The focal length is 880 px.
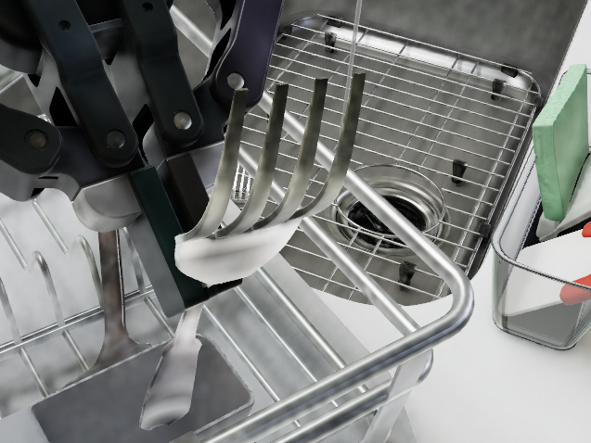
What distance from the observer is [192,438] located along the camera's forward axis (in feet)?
0.99

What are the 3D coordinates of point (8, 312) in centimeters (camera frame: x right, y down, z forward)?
(-14.5, 4.6, 45.0)

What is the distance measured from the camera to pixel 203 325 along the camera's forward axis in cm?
51.0

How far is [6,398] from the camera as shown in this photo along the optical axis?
46.6cm

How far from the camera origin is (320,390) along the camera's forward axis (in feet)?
1.05

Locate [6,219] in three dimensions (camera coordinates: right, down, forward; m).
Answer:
(-0.185, -0.002, 0.569)

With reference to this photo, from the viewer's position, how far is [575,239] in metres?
0.53

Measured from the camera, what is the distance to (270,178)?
162 millimetres

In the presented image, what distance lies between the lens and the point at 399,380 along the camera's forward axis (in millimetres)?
363

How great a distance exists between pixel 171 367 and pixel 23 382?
227 mm

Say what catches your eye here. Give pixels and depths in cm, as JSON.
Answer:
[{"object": "silver dish rack", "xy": [363, 371], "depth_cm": 32.9}, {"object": "metal fork", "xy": [208, 246], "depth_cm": 19.0}, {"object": "green sponge", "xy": [557, 117], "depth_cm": 54.2}, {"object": "sink bottom grid", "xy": [457, 176], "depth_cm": 101.0}]

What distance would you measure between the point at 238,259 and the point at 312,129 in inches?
2.11

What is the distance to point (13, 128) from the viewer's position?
210 mm
